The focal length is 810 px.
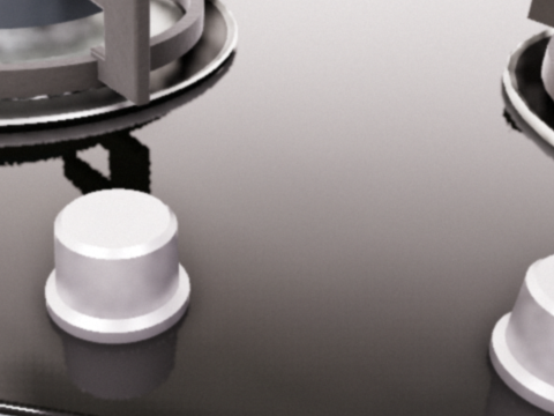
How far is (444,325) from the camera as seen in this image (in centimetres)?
23.7

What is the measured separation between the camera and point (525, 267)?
10.45 inches

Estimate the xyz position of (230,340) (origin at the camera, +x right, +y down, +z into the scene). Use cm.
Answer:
(-1.3, 3.7, 22.4)

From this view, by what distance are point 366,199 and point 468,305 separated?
62 millimetres

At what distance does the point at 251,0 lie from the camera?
1.534 ft

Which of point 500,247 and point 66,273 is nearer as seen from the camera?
point 66,273

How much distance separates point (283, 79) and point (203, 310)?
0.559ft

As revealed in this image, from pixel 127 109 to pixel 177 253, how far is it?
0.122 meters

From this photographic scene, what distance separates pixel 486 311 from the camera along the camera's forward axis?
24.4cm

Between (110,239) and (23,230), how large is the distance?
6.1cm

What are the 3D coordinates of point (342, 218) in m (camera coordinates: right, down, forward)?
(0.022, 0.004, 0.281)

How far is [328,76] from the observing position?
0.383 m

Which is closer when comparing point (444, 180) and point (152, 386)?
point (152, 386)

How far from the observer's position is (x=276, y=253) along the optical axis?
10.26 inches

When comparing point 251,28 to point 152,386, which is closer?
point 152,386

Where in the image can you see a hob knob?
(117, 243)

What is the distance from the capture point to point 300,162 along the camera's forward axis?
0.312 metres

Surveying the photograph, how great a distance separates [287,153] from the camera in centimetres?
31.8
